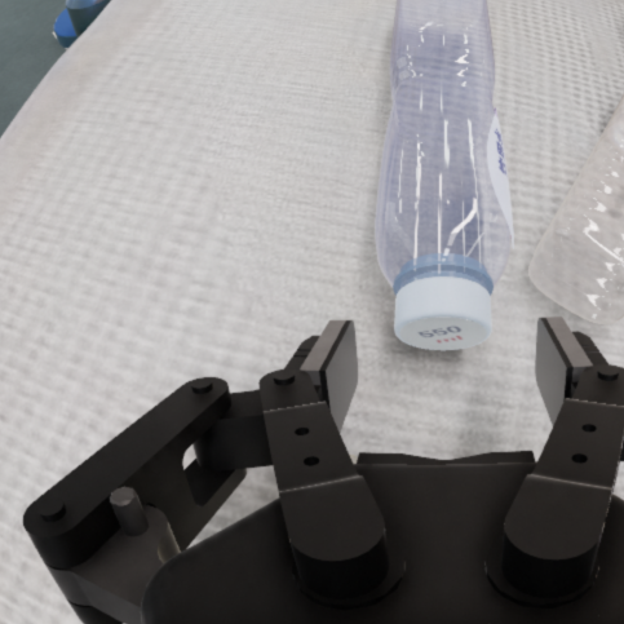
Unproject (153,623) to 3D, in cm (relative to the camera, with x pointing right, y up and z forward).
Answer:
(-2.3, -4.0, 5.6)

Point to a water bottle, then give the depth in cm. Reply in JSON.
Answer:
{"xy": [433, 113], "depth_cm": 19.2}

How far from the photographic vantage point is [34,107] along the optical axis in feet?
0.951

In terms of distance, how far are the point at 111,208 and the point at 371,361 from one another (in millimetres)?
154

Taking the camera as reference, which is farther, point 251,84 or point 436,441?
point 251,84

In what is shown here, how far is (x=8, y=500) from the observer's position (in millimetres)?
190

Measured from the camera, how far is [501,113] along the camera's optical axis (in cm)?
26.4

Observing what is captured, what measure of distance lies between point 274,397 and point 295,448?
0.028 metres

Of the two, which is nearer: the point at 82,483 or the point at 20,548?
the point at 82,483

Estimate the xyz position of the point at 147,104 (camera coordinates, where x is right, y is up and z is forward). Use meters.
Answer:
(-0.105, 0.120, 0.281)

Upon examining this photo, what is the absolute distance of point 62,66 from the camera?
1.005ft

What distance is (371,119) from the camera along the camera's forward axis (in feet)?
0.872

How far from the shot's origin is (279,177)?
0.825 feet

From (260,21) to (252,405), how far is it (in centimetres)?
29.5

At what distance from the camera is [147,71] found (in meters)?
0.295

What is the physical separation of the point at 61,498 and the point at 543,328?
12.5cm

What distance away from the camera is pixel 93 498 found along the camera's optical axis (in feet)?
0.258

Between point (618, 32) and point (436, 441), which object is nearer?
point (436, 441)
